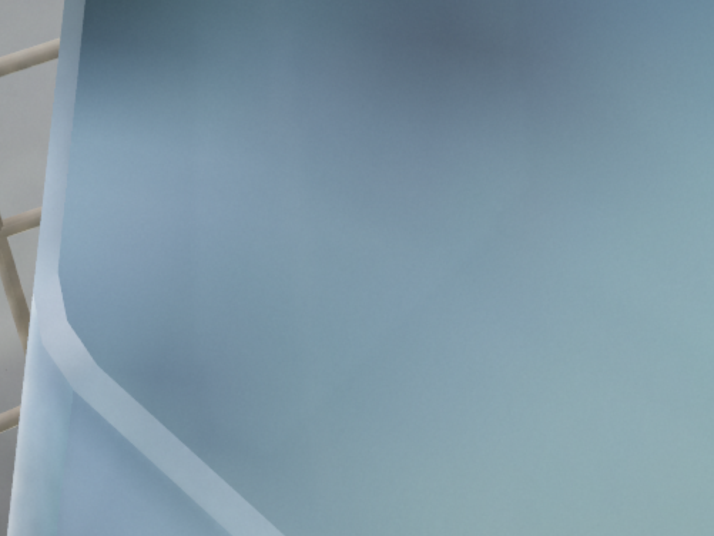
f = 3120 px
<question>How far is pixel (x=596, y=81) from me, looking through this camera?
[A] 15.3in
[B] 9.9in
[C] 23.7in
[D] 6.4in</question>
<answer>A</answer>
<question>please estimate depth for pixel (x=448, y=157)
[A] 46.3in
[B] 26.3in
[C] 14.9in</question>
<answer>C</answer>
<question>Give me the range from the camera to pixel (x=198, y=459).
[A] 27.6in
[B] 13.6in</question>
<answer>B</answer>
